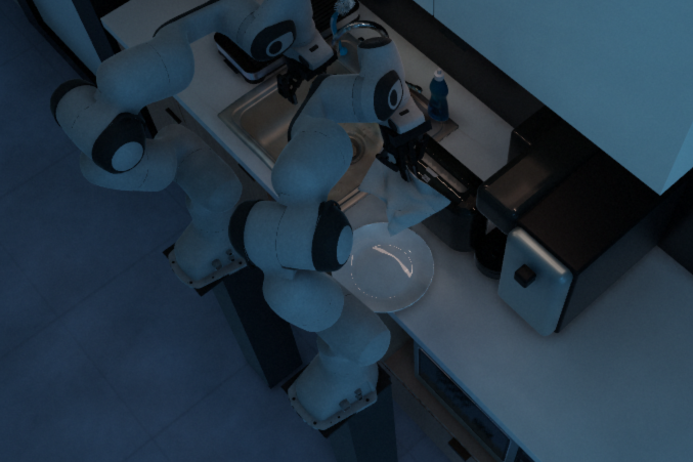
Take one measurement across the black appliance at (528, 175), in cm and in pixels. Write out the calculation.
Physical size ≈ 11.6 cm
Opposite edges: (513, 158), (546, 195)
Apparent size = √((546 - 513)² + (195 - 158)²) = 50 px
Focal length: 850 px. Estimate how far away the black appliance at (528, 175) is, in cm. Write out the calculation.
Depth = focal length × physical size / apparent size = 850 × 11.6 / 50 = 197.2 cm
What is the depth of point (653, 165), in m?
1.414
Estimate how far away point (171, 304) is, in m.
3.080
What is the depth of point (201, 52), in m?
2.506
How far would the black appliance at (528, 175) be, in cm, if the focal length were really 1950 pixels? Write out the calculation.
Depth = focal length × physical size / apparent size = 1950 × 11.6 / 50 = 452.4 cm
